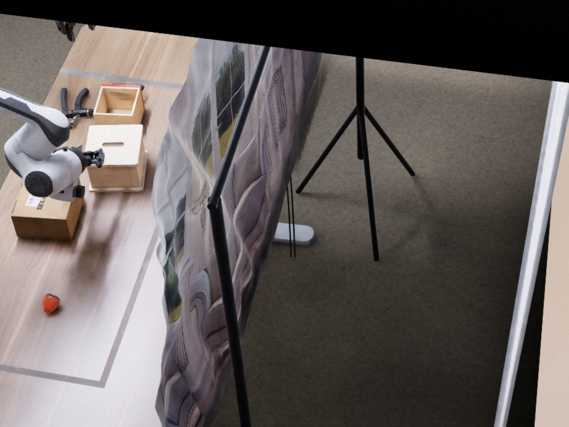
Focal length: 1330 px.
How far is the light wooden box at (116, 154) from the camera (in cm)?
370.8
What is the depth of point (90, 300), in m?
3.380
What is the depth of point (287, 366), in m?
4.245
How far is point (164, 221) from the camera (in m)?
2.519
